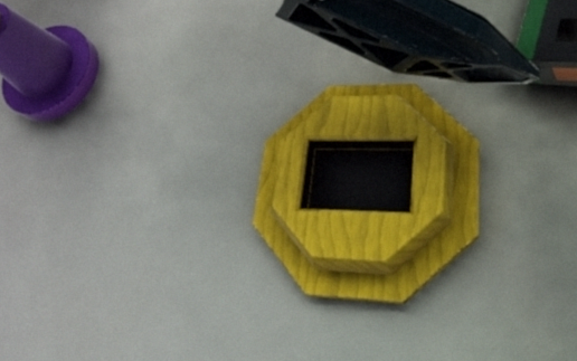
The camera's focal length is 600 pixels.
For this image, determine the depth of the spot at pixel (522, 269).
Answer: I'd say 19 centimeters.
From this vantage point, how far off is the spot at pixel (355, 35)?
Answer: 16 centimeters from the camera.
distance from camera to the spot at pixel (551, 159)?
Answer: Roughly 20 centimeters from the viewpoint.
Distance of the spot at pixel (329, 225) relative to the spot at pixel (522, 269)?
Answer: Approximately 6 centimeters.
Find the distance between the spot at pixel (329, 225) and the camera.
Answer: Roughly 20 centimeters.
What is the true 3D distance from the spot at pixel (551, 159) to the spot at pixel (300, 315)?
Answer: About 10 centimeters apart.
